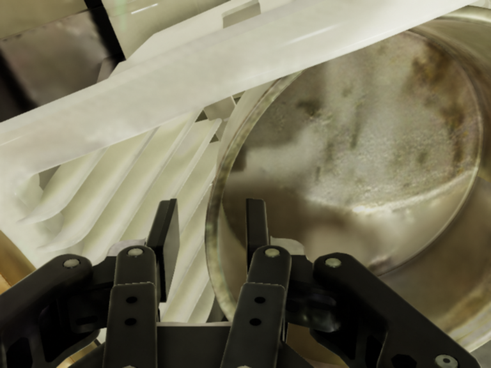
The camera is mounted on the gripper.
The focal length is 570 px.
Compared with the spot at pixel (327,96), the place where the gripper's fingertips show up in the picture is lower.
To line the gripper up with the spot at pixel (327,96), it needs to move 5 centimetres right.
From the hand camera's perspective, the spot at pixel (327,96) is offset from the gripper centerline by 4 centimetres up.
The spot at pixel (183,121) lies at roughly 28 centimetres from the camera.
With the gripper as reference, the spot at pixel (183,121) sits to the left.
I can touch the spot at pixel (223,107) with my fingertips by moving 0 centimetres right, 2 centimetres up and 9 centimetres forward.
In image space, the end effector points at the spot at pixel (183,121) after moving up.
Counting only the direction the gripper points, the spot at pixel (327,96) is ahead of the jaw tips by 5 centimetres.
